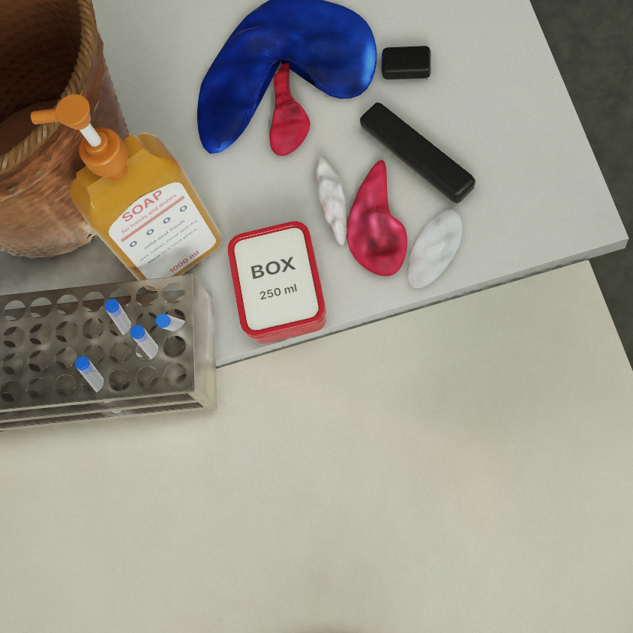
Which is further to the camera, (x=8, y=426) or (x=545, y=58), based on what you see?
(x=545, y=58)

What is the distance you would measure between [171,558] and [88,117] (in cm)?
42.2

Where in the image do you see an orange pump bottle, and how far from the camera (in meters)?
[126, 186], 0.840 meters

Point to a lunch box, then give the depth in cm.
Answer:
[286,304], 94.2 cm

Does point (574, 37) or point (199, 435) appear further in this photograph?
point (574, 37)

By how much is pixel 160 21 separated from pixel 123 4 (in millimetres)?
54

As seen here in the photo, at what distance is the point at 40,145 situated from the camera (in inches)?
32.19

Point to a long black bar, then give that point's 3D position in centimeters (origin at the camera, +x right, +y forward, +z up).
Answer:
[395,131], at (8.2, 99.9, 19.1)

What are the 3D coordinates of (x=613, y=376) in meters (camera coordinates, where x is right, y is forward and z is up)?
(0.282, 0.919, -0.057)

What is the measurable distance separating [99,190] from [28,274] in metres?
0.24

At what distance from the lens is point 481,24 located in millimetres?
1051

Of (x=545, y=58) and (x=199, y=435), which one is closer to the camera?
(x=199, y=435)

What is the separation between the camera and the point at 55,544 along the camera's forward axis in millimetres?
947

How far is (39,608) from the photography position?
0.93 meters

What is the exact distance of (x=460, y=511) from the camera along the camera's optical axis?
900mm

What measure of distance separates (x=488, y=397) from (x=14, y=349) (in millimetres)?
448

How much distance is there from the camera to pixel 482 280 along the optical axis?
0.96 meters

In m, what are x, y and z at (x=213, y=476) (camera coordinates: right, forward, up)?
(-0.100, 0.946, -0.155)

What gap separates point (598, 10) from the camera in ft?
6.25

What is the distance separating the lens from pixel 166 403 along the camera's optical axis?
917 millimetres
